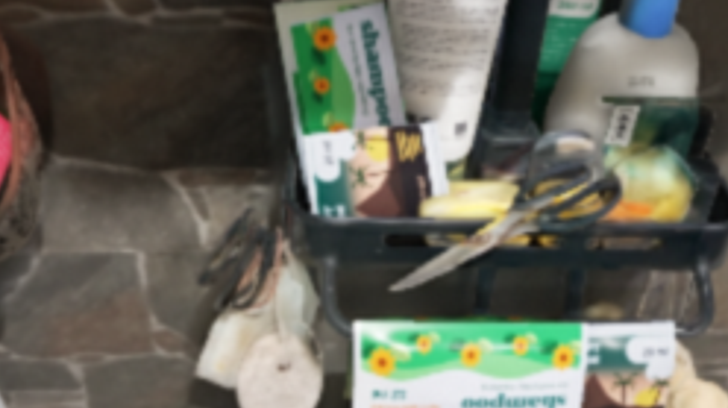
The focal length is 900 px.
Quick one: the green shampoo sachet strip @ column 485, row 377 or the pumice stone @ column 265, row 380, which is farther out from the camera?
pumice stone
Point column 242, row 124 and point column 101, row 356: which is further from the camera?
point column 101, row 356
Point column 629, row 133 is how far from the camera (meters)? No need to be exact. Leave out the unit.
0.57
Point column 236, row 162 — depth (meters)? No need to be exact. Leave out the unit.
0.66
